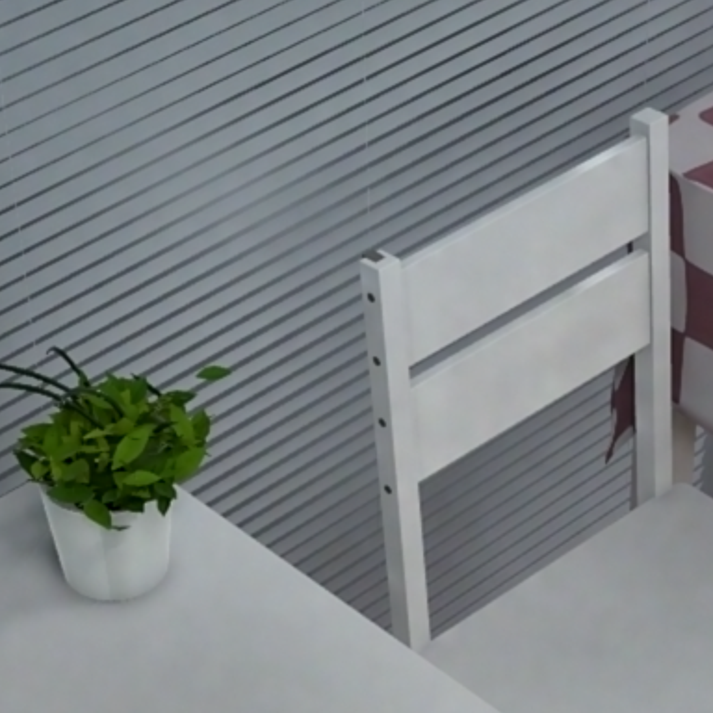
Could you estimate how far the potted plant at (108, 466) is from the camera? 6.4 feet
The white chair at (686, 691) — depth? 8.0 feet
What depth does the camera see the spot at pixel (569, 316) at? 8.0 feet
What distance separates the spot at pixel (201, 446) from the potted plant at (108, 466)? 0.3 feet
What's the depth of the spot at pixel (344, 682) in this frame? 6.4 feet
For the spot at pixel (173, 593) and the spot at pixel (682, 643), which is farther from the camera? the spot at pixel (682, 643)
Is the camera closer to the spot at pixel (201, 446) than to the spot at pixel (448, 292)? yes
